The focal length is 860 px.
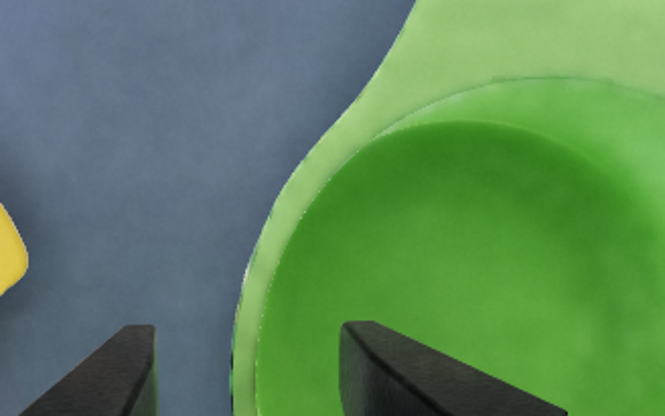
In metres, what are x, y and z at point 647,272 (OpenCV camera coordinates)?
(0.051, 0.010, 0.158)

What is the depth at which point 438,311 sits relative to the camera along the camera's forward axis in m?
0.16

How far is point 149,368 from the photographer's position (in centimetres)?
9.1

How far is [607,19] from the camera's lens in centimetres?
11.3

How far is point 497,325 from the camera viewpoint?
0.16 m

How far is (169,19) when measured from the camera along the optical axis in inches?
5.99

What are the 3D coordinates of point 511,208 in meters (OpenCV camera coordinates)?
(0.031, 0.000, 0.161)

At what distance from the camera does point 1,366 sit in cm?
14.7

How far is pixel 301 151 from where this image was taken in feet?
0.51

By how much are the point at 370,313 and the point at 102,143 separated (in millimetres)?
56

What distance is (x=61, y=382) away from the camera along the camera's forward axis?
3.34 inches

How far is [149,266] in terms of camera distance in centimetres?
15.1

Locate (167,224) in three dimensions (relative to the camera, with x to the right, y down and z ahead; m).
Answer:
(-0.030, 0.003, 0.152)
